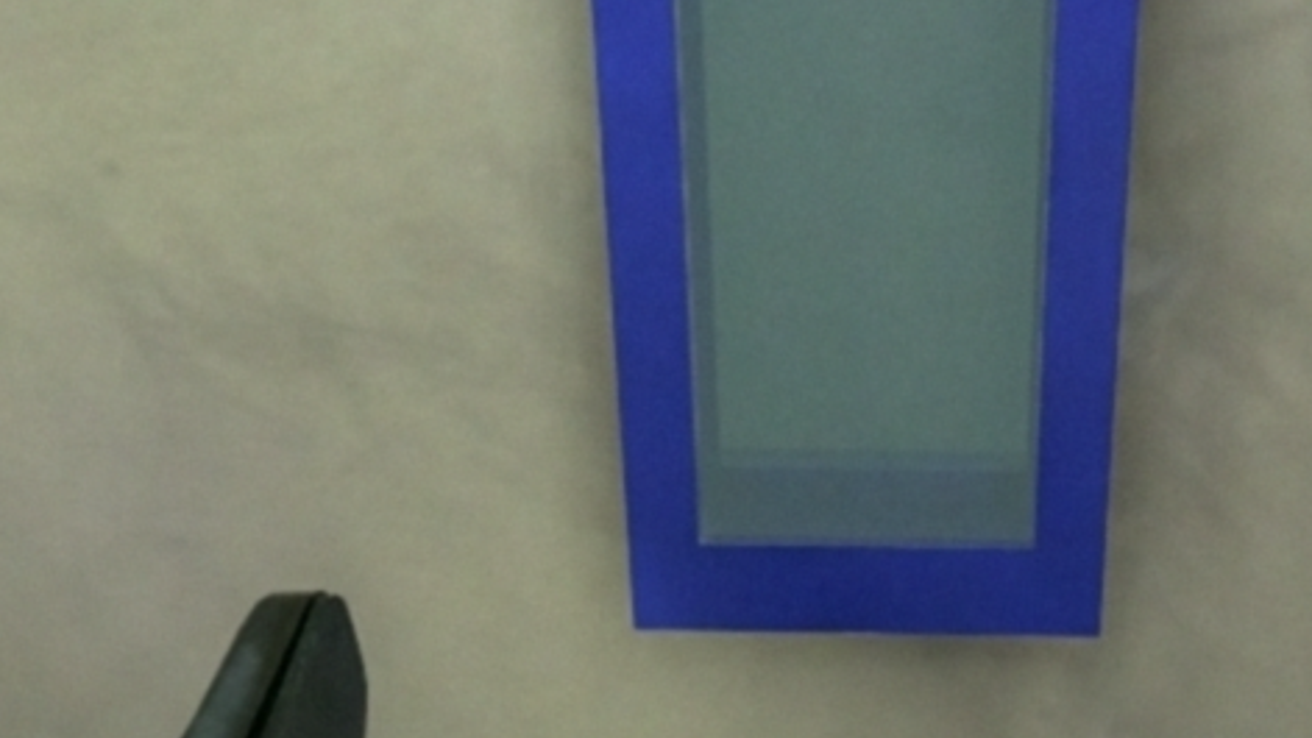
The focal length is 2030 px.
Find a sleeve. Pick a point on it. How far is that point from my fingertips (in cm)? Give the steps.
Where the fingertips would meet: at (879, 728), depth ≈ 16.3 cm
Sleeve: at (867, 279), depth ≈ 18.2 cm
Forward = object depth − fingertip depth = 18.2 − 16.3 = 1.9 cm
Right of the fingertips ≈ -0.2 cm
Down from the fingertips ≈ -3.9 cm
Straight-line distance = √(forward² + right² + down²) = √(1.9² + (-0.2)² + (-3.9)²) = 4.3 cm
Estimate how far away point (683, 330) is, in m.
0.184
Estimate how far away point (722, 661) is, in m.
0.227
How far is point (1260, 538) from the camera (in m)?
0.220
